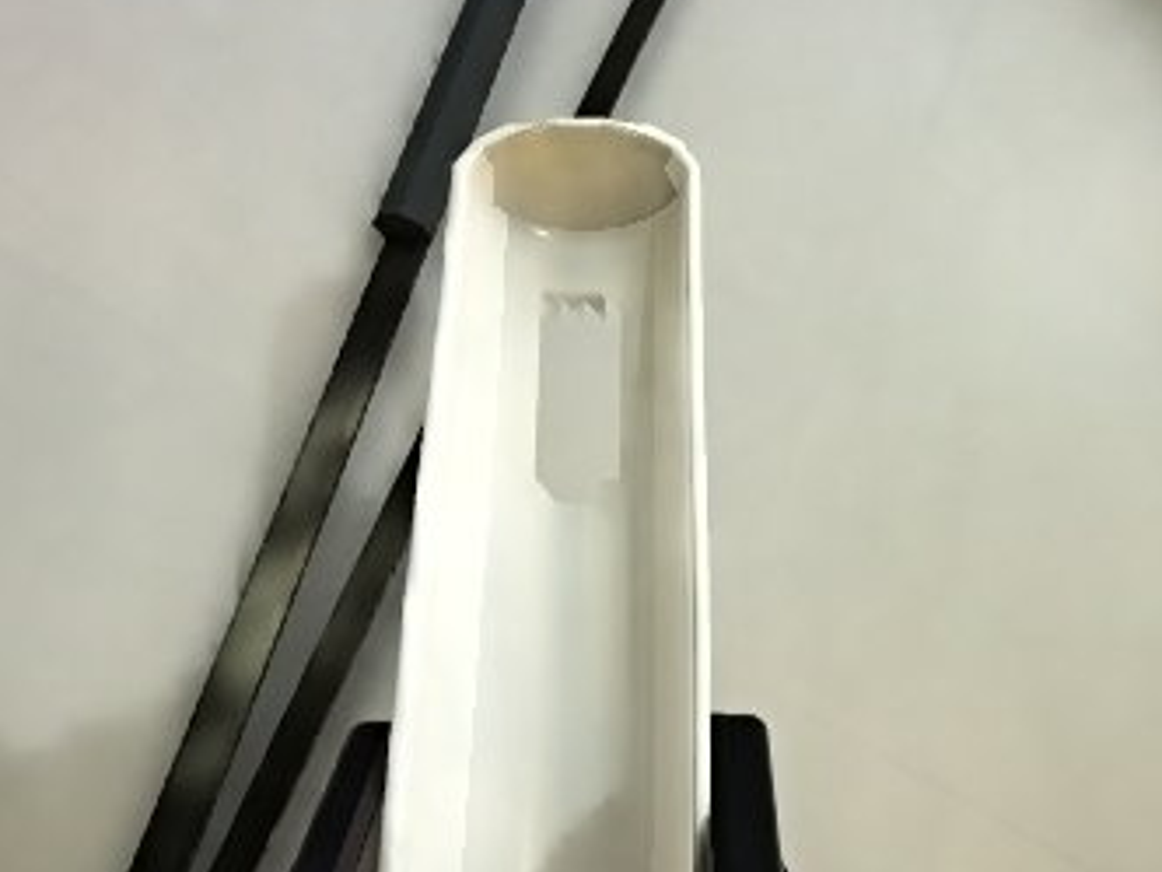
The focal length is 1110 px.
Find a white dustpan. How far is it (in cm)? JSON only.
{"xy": [509, 744], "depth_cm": 11.8}
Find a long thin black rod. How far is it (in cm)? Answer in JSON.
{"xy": [323, 471], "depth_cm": 22.0}
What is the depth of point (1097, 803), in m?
0.200
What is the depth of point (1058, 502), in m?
0.225
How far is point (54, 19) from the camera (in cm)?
28.0
